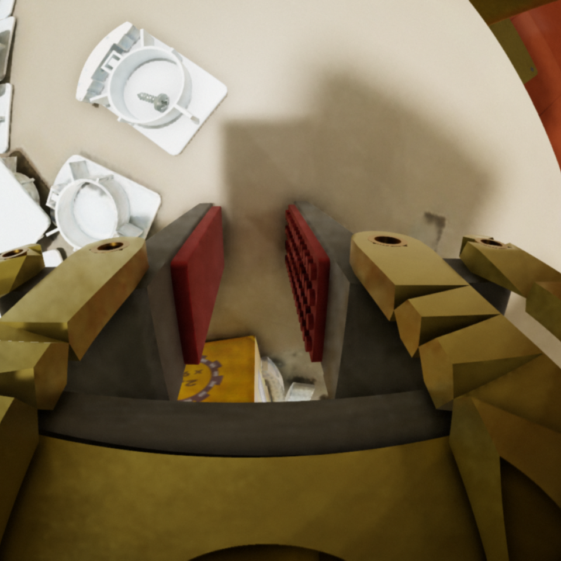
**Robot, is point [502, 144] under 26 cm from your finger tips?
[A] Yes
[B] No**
[A] Yes

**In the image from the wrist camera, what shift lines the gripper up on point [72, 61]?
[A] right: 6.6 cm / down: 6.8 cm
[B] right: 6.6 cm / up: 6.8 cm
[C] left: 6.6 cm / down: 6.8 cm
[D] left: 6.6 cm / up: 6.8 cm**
[D] left: 6.6 cm / up: 6.8 cm

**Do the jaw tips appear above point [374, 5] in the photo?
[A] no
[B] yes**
[A] no

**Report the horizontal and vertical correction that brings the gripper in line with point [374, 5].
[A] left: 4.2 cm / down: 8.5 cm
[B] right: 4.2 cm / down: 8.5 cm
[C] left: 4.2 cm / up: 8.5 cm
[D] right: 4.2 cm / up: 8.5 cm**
[D] right: 4.2 cm / up: 8.5 cm

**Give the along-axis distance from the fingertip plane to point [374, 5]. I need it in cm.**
0.7 cm

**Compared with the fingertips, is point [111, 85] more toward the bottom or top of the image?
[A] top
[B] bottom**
[A] top

